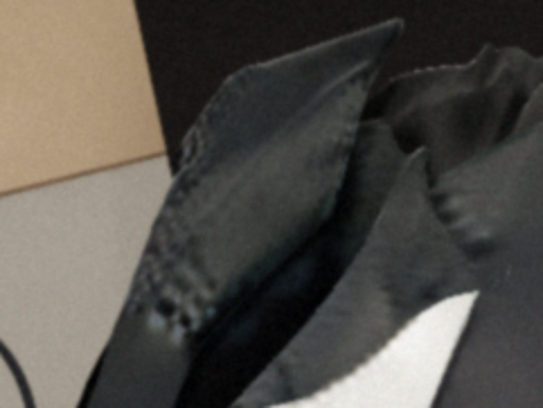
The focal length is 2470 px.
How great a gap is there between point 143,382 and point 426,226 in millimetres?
143

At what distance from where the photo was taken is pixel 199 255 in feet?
3.54

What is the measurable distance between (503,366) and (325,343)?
3.06 inches

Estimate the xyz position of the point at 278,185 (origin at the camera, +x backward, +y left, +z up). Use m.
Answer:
(-1.100, -0.003, 0.008)

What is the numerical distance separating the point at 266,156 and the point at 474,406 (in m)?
0.16

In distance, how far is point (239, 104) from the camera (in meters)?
1.14

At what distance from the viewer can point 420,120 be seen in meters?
1.14

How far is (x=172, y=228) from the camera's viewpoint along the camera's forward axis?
109.6 centimetres

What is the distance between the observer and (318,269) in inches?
42.67

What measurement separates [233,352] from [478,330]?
0.11 metres

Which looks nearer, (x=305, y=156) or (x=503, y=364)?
(x=503, y=364)

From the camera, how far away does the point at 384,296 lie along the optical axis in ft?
3.49

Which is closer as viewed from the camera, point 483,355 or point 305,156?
point 483,355

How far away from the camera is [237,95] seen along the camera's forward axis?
1142 millimetres

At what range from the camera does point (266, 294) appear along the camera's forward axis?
1.08 meters

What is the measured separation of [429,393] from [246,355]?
91mm

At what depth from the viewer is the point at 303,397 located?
3.401 ft

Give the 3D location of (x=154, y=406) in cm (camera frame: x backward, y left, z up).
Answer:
(-103.7, 4.9, -8.5)

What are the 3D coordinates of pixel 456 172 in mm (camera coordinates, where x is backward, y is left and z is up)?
(-1099, -82, 14)
